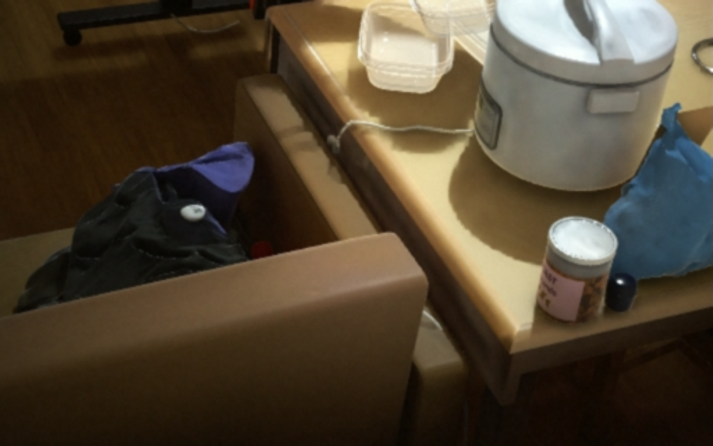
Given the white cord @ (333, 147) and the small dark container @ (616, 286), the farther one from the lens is the white cord.
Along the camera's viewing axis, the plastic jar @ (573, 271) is 6 feet out.
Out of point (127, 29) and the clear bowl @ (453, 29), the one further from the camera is point (127, 29).
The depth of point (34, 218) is 10 feet.
